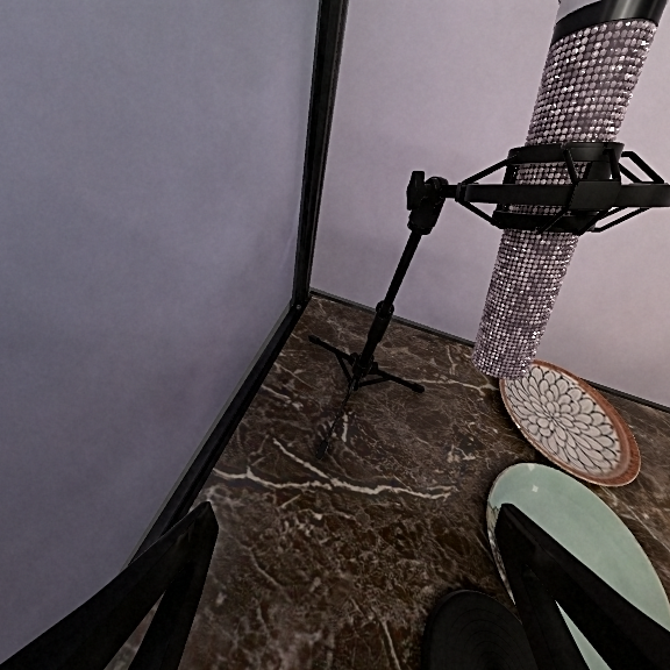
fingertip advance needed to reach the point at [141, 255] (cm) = 11.2
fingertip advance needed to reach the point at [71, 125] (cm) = 7.4
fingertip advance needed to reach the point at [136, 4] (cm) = 10.7
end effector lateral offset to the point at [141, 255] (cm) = left: 13.2
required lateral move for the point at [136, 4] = left
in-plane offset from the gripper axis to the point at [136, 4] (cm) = left: 10.1 / up: 18.3
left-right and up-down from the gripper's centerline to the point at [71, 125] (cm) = left: 12.0 / up: 12.9
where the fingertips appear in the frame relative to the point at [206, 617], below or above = above
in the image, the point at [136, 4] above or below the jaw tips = above
